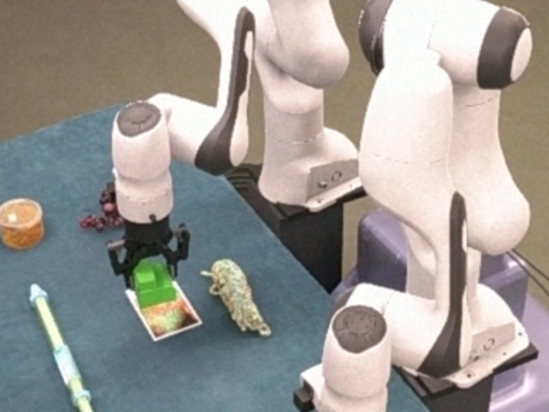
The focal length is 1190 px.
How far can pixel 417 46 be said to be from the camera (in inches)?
59.13

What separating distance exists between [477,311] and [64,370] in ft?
2.224

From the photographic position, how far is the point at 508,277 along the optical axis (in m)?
2.242

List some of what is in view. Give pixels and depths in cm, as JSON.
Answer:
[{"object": "green block", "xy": [156, 274], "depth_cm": 197.0}]

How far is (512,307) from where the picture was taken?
2293 mm

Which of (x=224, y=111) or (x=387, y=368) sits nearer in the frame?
(x=387, y=368)

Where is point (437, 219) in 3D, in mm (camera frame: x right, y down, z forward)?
(203, 17, 1512)

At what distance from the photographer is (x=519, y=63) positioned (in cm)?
149.1

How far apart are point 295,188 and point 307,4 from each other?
0.393 metres

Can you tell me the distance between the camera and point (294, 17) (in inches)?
80.49

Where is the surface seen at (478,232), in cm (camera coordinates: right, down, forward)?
(28.8, 3.7, 171.7)

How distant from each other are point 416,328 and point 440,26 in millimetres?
391

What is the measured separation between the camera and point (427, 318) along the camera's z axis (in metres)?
1.578

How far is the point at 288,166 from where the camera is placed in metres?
2.265

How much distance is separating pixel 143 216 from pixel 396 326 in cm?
46.8

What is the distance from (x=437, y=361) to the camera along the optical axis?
1.571 m
